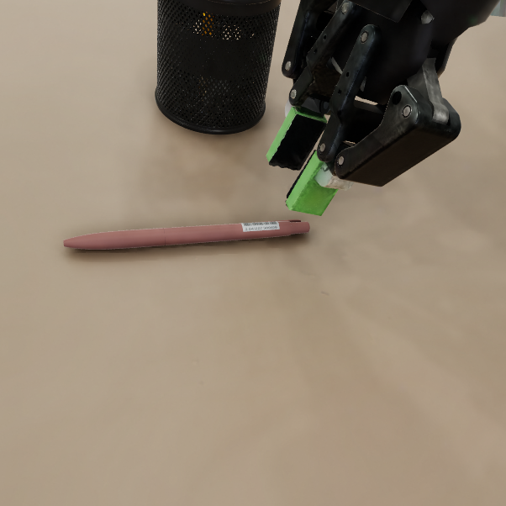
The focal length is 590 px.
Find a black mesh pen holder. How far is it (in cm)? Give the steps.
Position in the image: (250, 60)
Endpoints: (157, 64), (269, 67)
Size in pixels = √((269 - 157)² + (67 - 64)²) = 112 px
True size ≈ 7.7 cm
Distance from the camera = focal length · true size / size in pixels = 590 · 7.7 / 112 = 40.6 cm
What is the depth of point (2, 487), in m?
0.242
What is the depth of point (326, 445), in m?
0.282
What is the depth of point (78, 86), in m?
0.427
